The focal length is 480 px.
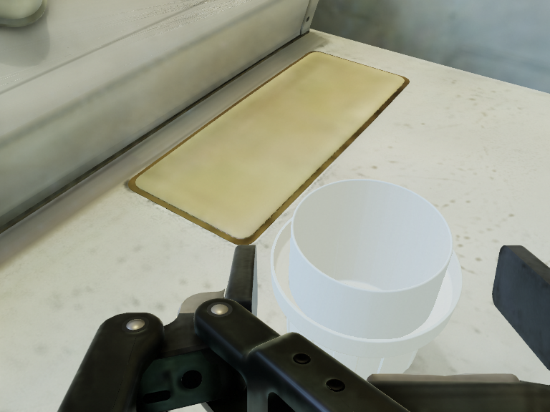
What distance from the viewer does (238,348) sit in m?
0.10

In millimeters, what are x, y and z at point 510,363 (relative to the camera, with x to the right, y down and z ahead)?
(102, 68, 208)

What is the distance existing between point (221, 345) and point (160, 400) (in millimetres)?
21

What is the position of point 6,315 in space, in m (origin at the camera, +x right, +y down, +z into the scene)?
(-0.124, 0.051, 0.223)

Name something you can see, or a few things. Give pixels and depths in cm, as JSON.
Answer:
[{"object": "white cap", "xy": [401, 272], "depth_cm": 21.6}, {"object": "yellowish rectangular panel", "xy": [250, 146], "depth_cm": 31.8}]

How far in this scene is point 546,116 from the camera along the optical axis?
0.35 m

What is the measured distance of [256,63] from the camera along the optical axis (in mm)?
406

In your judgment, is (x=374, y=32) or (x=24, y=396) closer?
(x=24, y=396)

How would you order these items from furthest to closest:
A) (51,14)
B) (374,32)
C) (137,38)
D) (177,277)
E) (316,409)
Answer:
(374,32) > (137,38) > (51,14) > (177,277) > (316,409)

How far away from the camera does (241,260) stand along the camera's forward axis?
0.466 feet

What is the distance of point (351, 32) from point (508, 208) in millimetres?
349

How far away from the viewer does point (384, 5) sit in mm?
519

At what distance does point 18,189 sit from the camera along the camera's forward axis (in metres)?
0.26

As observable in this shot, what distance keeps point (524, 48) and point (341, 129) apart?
252 mm

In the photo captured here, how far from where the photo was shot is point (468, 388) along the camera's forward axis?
0.301ft

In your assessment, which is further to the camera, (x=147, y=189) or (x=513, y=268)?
(x=147, y=189)

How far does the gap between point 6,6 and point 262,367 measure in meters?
0.24

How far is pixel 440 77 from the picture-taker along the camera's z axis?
0.40 meters
